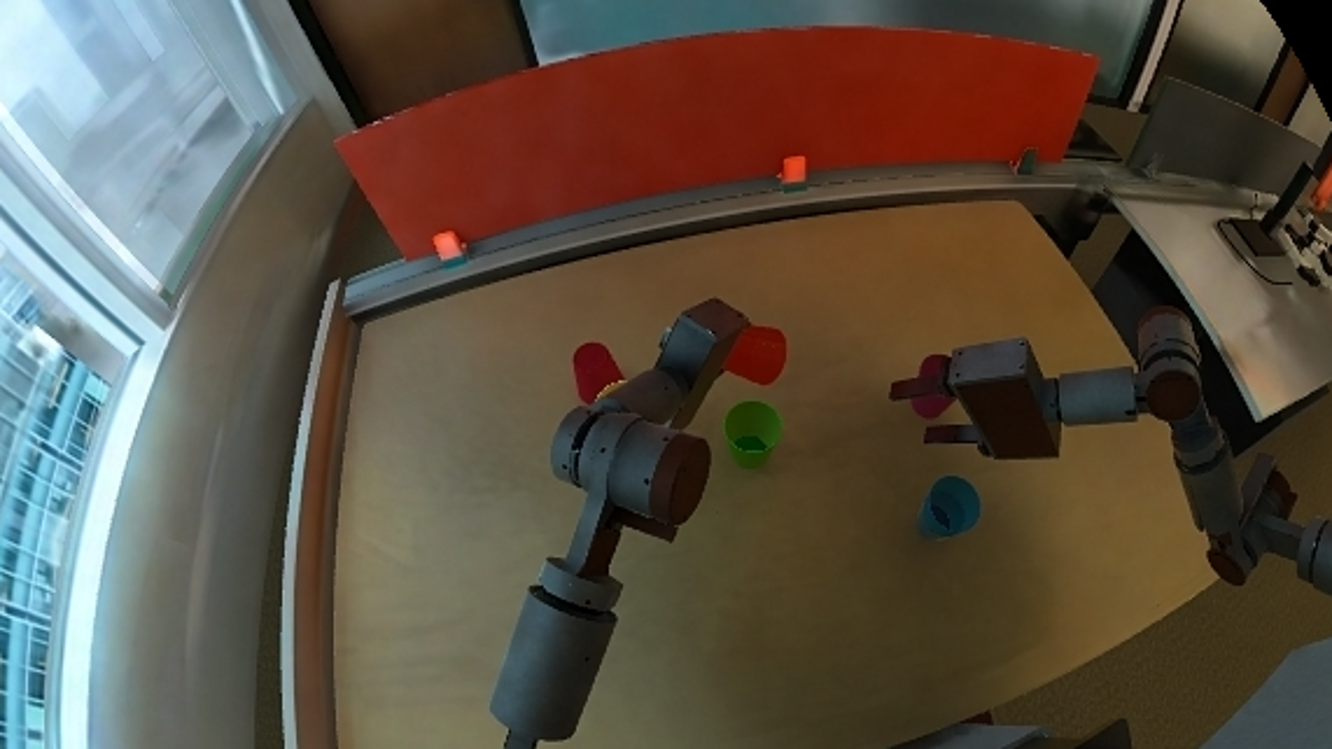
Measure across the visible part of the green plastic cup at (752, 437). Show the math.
Physical span ≈ 9.0 cm
Edges: (752, 401), (752, 468)
Apparent span = 468 − 401 = 67 px
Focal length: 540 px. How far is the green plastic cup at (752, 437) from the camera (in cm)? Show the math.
Distance = focal length × physical span ÷ apparent span = 540 × 9.0 ÷ 67 = 72.5 cm
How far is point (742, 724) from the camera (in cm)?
59.7
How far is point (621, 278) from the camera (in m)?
0.936
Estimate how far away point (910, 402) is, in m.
0.745
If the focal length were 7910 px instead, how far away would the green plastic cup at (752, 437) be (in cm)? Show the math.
Distance = focal length × physical span ÷ apparent span = 7910 × 9.0 ÷ 67 = 1062.5 cm
